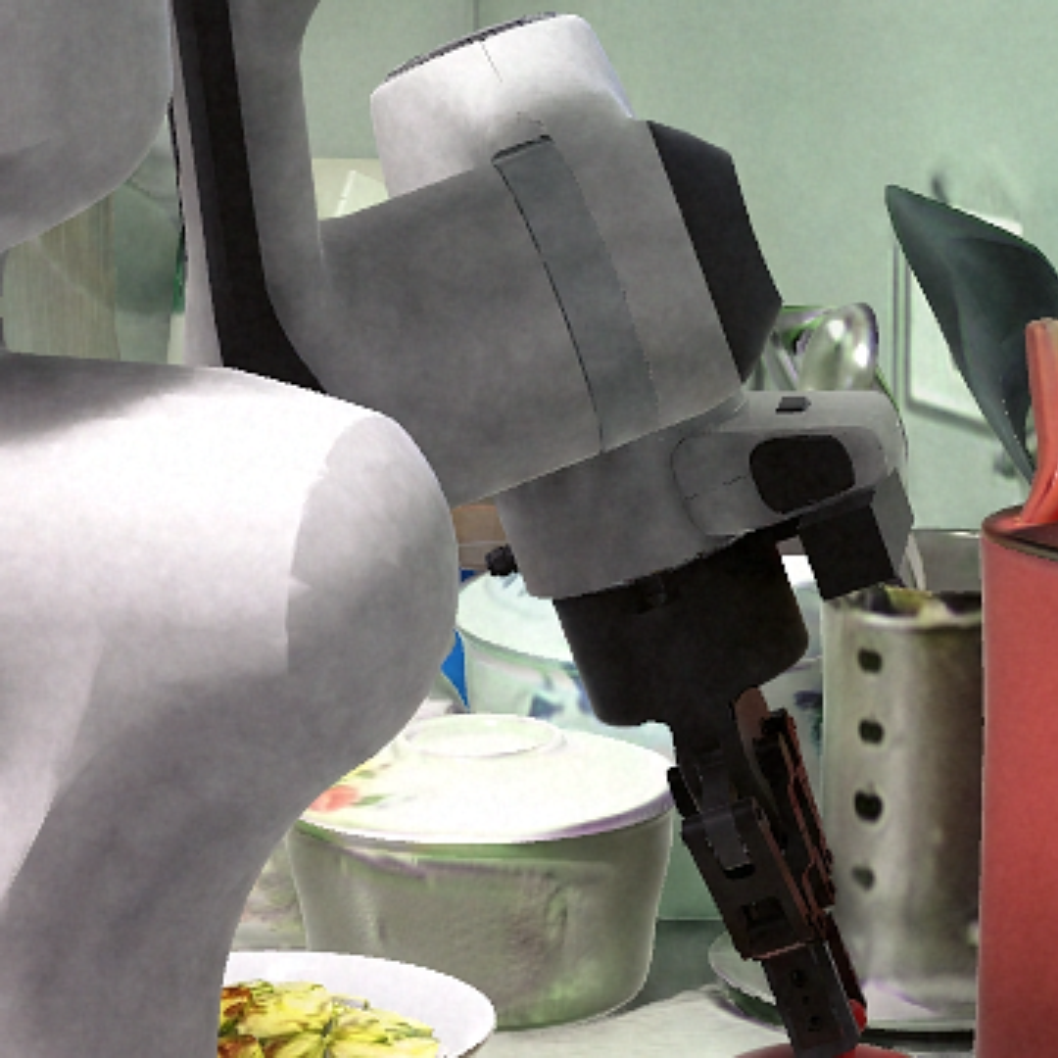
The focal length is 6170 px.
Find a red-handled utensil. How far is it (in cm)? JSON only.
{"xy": [1050, 412], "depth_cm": 231.5}
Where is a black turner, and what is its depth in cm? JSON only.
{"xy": [974, 283], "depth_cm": 236.4}
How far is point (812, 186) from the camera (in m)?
2.67
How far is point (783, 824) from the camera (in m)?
2.00
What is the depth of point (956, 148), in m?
2.57
